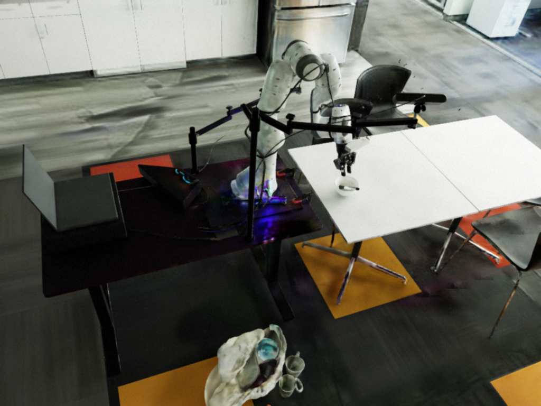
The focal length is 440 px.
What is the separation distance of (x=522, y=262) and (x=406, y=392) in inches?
37.47

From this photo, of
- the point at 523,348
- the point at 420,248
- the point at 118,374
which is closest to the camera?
the point at 118,374

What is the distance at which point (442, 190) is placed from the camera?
93.83 inches

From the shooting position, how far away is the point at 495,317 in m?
2.68

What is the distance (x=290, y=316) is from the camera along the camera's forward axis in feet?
8.21

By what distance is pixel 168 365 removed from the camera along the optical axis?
2.33 metres

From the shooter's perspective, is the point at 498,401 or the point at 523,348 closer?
the point at 498,401

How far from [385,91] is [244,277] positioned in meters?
1.81

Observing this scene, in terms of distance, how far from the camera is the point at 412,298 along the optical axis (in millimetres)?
2740

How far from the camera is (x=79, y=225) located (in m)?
1.81

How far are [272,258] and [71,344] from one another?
1174mm

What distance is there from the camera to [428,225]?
314.3 centimetres

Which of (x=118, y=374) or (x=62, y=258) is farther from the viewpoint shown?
(x=118, y=374)

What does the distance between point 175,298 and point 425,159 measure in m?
1.68

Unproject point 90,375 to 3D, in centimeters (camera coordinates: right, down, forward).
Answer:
(-91.7, 87.9, 226.2)

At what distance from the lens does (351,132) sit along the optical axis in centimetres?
152.5

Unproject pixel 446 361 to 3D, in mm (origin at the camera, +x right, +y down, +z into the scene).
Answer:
(971, 872, 2445)

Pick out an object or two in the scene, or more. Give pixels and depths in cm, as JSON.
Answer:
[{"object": "laptop", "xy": [58, 209], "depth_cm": 186.2}, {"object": "cup", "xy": [288, 383], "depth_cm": 226.5}, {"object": "mug", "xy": [297, 367], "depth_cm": 234.0}, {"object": "bag", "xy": [262, 354], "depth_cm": 231.6}, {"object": "chair", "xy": [503, 232], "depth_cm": 258.5}]
